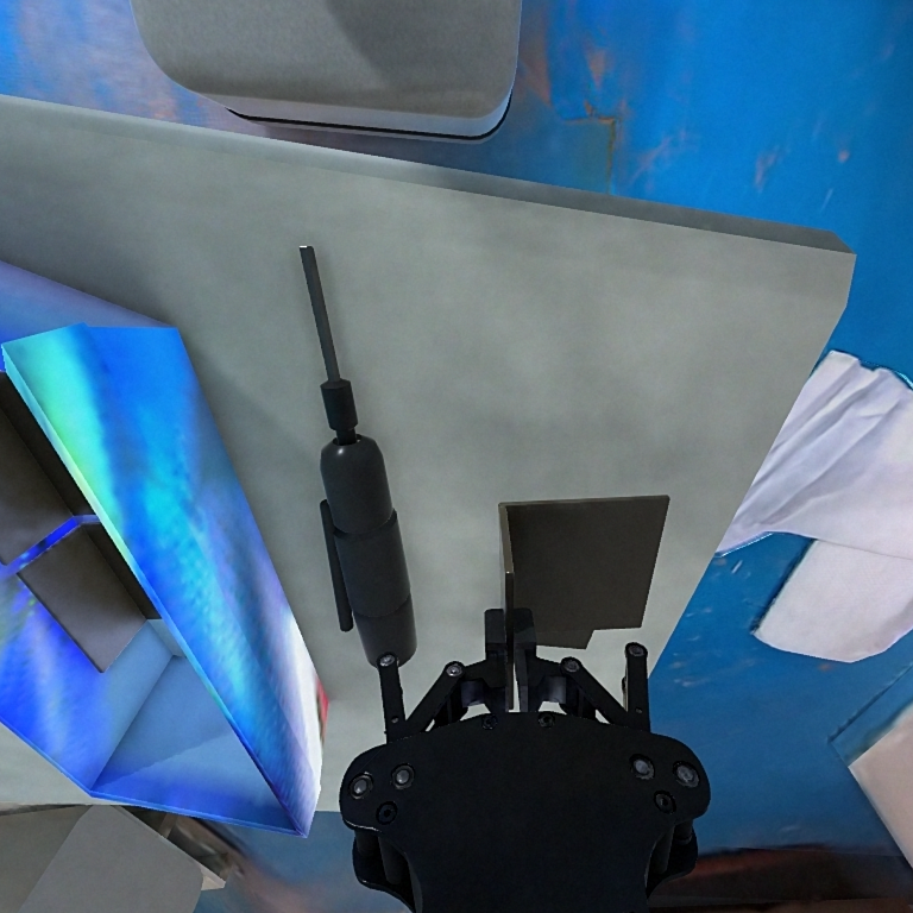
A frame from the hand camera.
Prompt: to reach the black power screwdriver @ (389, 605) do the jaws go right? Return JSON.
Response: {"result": false}

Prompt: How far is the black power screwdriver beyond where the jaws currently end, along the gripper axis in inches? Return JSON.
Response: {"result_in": 2.2}

